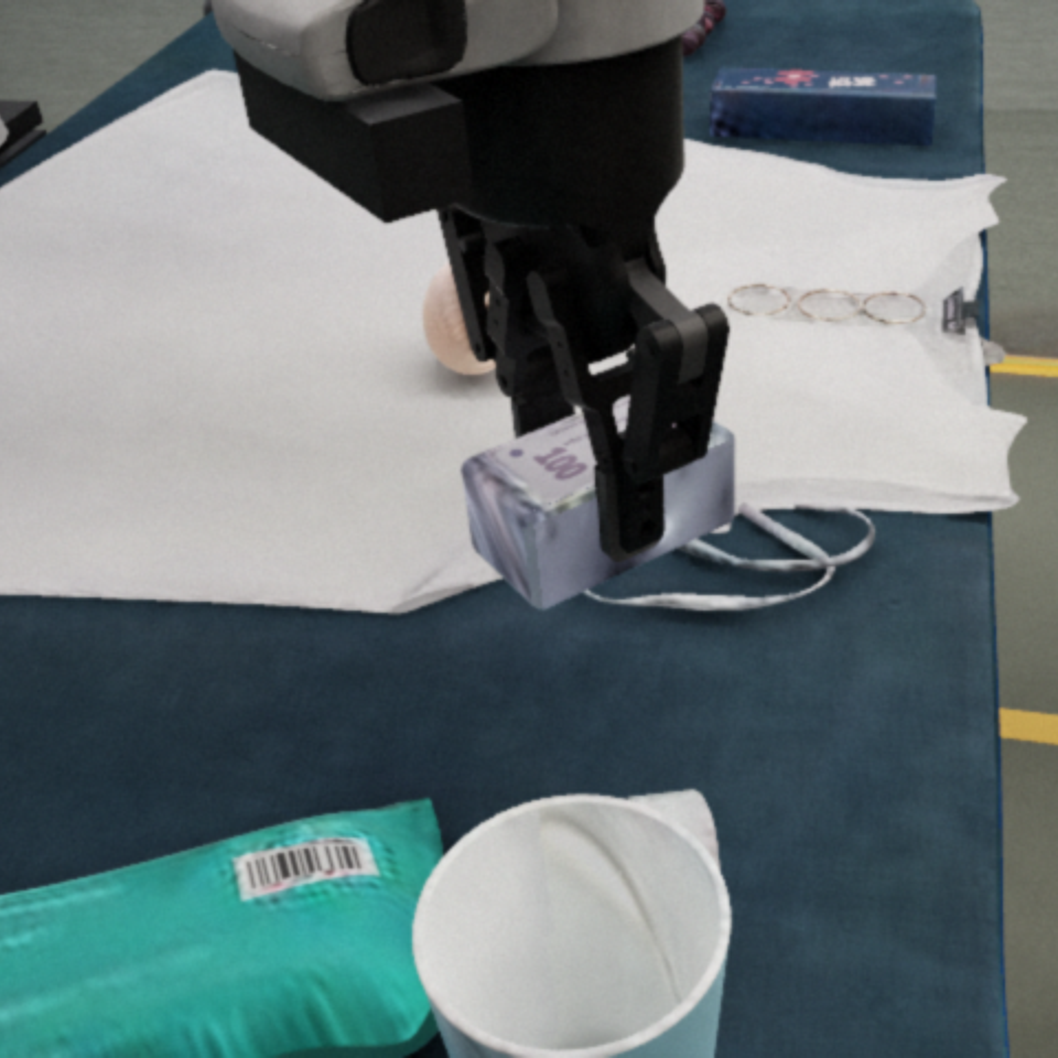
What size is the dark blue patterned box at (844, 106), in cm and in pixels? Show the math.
True size ≈ 15.7 cm
Opposite edges: (709, 102), (934, 110)
Size in pixels = √((934 - 709)² + (110 - 102)²) = 225 px
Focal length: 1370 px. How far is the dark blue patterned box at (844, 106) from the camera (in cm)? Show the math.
Distance from the camera = focal length × true size / size in pixels = 1370 × 15.7 / 225 = 95.6 cm
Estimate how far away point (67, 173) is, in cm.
97.1
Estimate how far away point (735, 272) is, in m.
0.816
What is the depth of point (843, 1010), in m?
0.425
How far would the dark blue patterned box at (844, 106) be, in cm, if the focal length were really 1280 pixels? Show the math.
Distance from the camera = focal length × true size / size in pixels = 1280 × 15.7 / 225 = 89.3 cm
